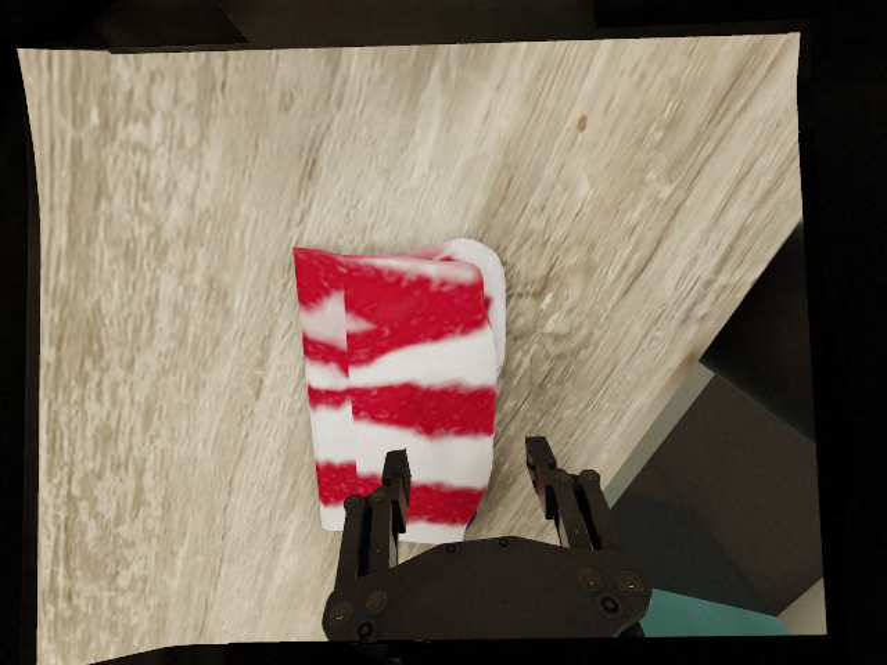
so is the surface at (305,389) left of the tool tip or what Yes.
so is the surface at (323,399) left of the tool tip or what Yes.
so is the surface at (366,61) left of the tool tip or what Yes.
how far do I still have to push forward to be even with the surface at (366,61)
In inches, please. The axial distance from the jaws to the surface at (366,61) is 2.7 in.
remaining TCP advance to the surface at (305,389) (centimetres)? In the pointing direction, the distance still to close between the jaws and the surface at (305,389) is 6.9 cm.
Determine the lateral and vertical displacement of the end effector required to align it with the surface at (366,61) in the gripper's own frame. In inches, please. The sideways and vertical offset from the gripper's axis to the surface at (366,61) is 1.7 in to the left and 6.5 in up.
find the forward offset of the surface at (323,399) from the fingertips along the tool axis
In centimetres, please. The approach depth from the fingertips to the surface at (323,399) is about 5.9 cm.
